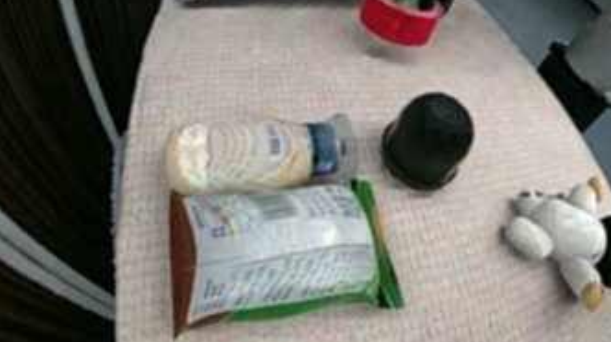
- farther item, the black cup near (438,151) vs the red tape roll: the red tape roll
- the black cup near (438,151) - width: 7.1 cm
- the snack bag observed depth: 18.3 cm
